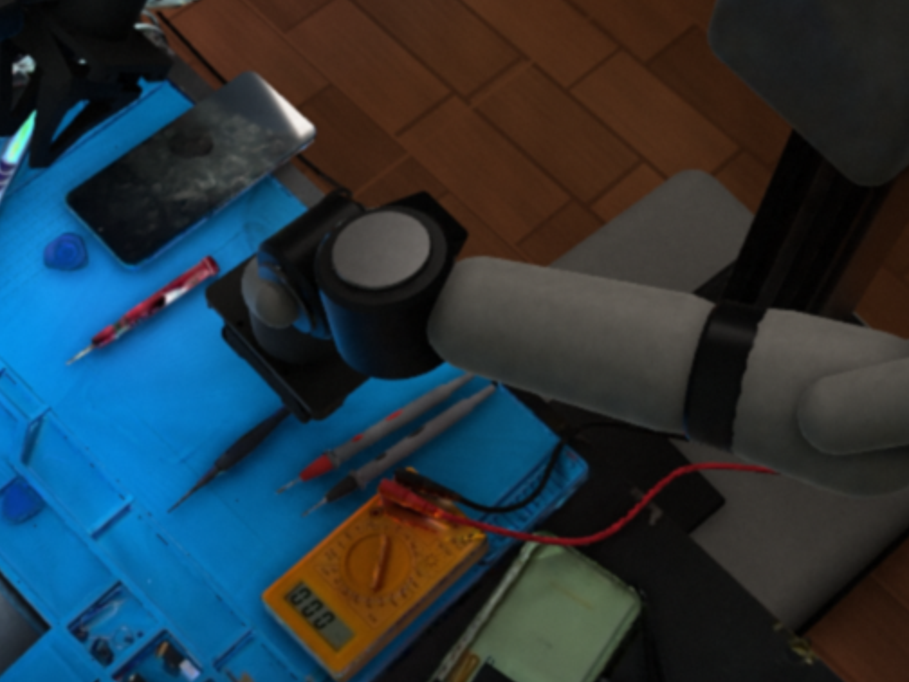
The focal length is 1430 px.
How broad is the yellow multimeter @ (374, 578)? approx. 7.0 cm
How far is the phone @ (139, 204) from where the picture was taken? approx. 94.3 cm
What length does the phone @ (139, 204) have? approx. 16.1 cm
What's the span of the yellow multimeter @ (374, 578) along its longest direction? approx. 12.4 cm
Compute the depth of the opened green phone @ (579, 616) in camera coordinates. approx. 84.7 cm
